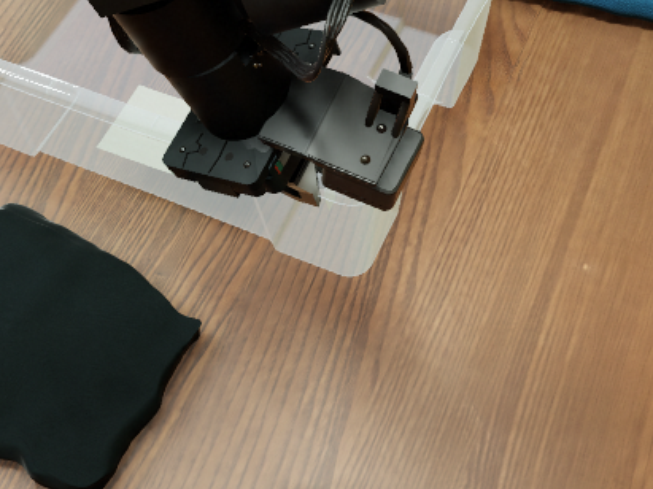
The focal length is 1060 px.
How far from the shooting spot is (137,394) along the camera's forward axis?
28.30 inches

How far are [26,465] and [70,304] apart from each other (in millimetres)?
119

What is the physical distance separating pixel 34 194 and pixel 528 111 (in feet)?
1.323

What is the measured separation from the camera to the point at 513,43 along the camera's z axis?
89.7 cm

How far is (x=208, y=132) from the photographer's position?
57.5cm

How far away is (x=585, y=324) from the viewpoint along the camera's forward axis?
0.758 meters

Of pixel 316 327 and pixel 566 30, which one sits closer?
pixel 316 327

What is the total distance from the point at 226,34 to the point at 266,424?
0.317 metres

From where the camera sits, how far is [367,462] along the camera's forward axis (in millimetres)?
712

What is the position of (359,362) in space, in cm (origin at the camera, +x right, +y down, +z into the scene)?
(2.3, 8.4, 75.1)

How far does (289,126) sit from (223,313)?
26.1 centimetres

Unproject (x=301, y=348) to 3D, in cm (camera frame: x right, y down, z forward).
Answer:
(-1.8, 7.5, 75.9)

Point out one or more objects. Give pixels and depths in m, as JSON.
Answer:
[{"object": "folded black cloth", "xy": [30, 291], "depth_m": 0.750}]

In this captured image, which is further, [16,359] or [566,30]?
[566,30]

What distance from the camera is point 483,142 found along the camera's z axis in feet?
2.774

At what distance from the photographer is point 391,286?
78.1cm

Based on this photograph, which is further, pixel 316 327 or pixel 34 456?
pixel 316 327

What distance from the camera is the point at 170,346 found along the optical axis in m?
0.737
